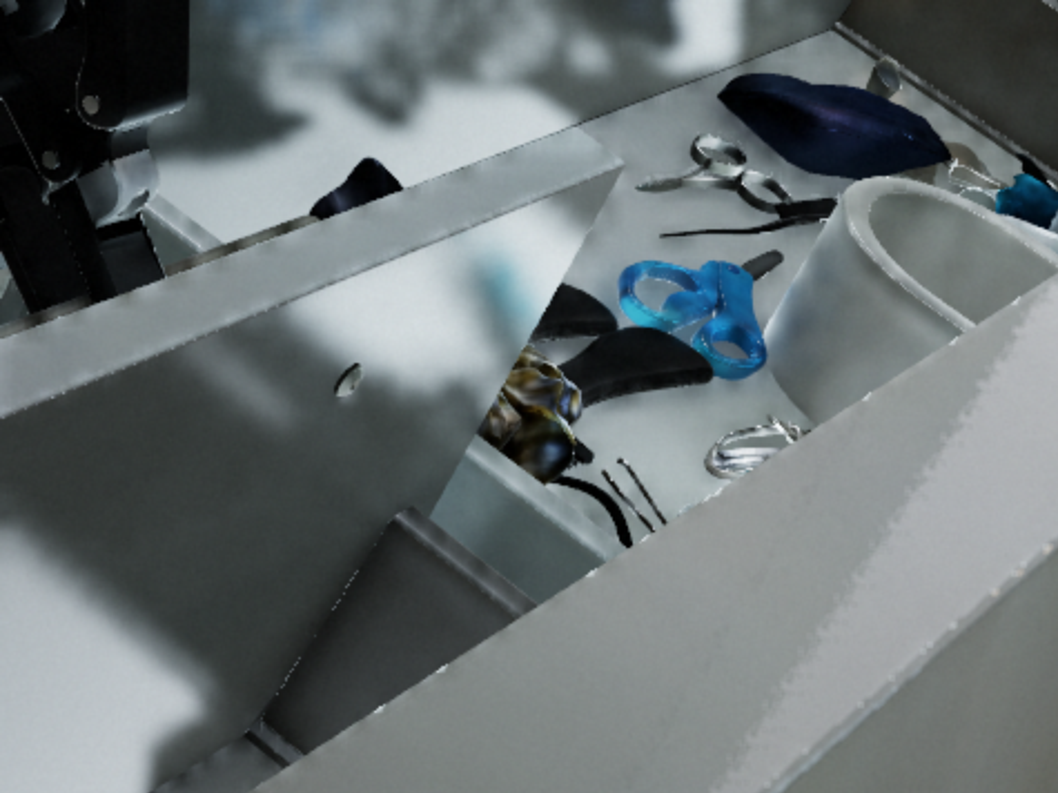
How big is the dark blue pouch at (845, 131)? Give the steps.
True span: about 9.9 cm
Opposite edges: (733, 113), (948, 149)
Apparent span = sqrt((948 - 733)^2 + (149 - 113)^2) = 218 px
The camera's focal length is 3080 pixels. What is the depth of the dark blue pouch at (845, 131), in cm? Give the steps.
Depth = focal length * true span / apparent span = 3080 * 9.9 / 218 = 139.9 cm
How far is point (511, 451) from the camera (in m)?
1.009
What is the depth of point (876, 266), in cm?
117.1
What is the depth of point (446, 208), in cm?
77.5
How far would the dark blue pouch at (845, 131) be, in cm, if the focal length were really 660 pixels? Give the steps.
Depth = focal length * true span / apparent span = 660 * 9.9 / 218 = 30.0 cm
